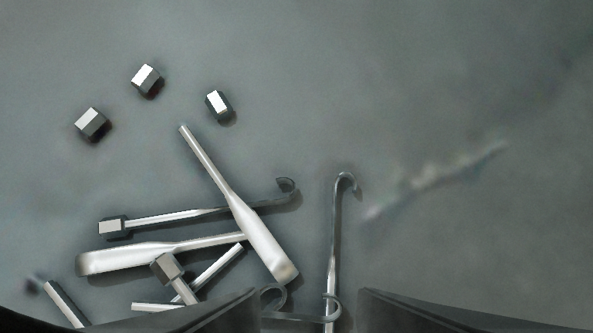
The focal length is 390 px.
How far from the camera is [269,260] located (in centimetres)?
18.4

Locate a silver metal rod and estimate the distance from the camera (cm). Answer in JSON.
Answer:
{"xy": [138, 255], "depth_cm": 18.7}

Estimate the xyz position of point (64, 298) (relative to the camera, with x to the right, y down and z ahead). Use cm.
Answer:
(-11.3, 6.4, 18.9)

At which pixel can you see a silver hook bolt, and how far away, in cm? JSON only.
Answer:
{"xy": [330, 287], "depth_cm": 18.6}

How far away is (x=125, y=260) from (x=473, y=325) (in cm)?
17.7

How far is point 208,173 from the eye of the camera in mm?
199

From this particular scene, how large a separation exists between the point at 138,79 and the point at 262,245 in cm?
11.3

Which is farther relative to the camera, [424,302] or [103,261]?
[103,261]

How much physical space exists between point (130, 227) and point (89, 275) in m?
0.03

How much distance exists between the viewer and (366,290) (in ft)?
0.30

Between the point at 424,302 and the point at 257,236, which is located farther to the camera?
the point at 257,236

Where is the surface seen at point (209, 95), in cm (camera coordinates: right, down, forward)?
(-4.6, -3.8, 20.8)

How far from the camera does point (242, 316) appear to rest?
0.236 ft

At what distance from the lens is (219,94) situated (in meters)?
0.21

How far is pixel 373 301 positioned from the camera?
0.08 m

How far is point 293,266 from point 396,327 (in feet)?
0.40

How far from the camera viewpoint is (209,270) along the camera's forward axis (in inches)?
7.44

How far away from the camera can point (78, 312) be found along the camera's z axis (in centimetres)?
18.9

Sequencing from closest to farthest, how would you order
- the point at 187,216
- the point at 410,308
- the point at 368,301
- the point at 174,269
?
the point at 410,308
the point at 368,301
the point at 174,269
the point at 187,216
